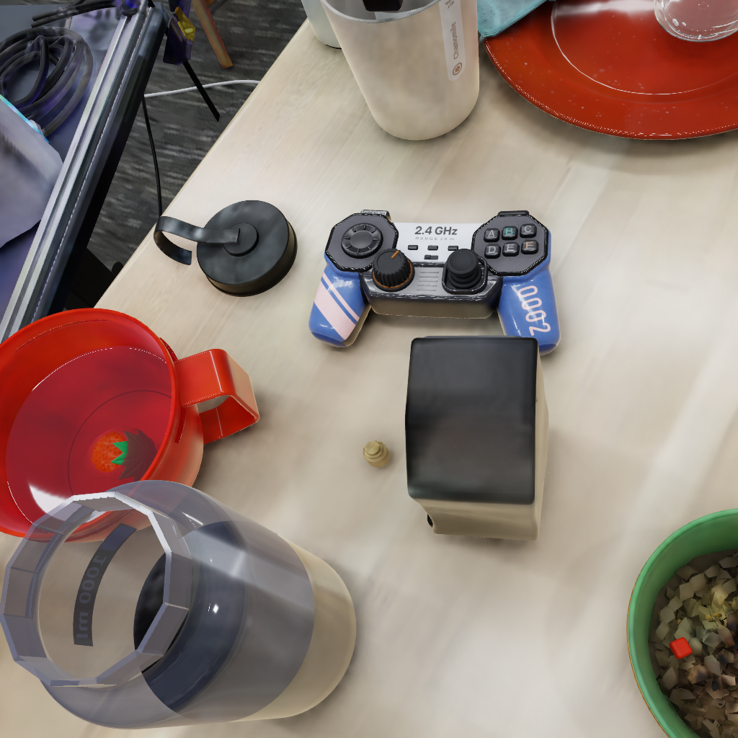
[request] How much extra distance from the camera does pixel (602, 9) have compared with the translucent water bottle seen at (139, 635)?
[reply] Pixel (602, 9) sits 18.9 centimeters further back.
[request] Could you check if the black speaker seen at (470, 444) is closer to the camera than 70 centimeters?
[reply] Yes.
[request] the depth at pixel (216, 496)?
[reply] 47.8 centimeters or so.
